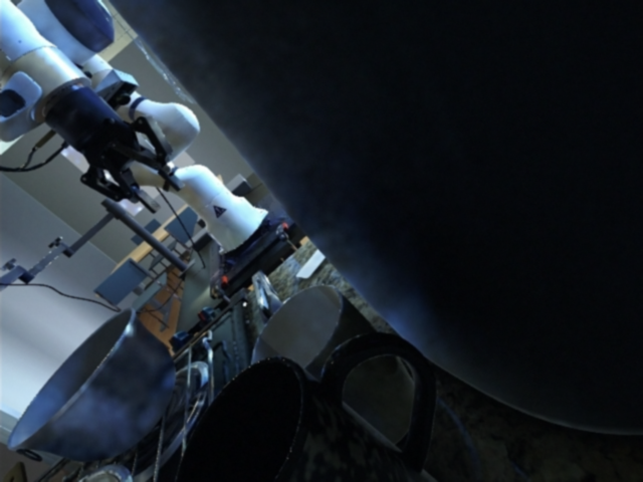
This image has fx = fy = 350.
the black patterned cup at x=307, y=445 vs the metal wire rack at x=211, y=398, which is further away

the metal wire rack

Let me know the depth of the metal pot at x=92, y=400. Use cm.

approx. 39.6 cm

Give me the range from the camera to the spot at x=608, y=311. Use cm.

approx. 13.4 cm

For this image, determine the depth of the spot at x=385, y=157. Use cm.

approx. 12.2 cm

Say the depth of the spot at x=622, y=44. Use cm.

approx. 9.0 cm

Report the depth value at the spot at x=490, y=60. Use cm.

approx. 9.3 cm

